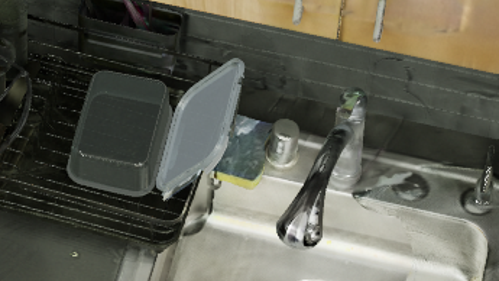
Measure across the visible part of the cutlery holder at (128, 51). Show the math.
True span ≈ 15.5 cm
Opposite edges: (78, 19), (179, 44)
Apparent span = √((179 − 78)² + (44 − 19)²) = 104 px
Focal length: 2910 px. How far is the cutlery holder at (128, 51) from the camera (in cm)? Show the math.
Distance = focal length × true span ÷ apparent span = 2910 × 15.5 ÷ 104 = 433.7 cm
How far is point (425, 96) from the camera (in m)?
4.37
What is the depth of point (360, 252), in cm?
441.2
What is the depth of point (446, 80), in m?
4.33
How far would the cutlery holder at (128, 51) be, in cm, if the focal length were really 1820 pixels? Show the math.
Distance = focal length × true span ÷ apparent span = 1820 × 15.5 ÷ 104 = 271.2 cm
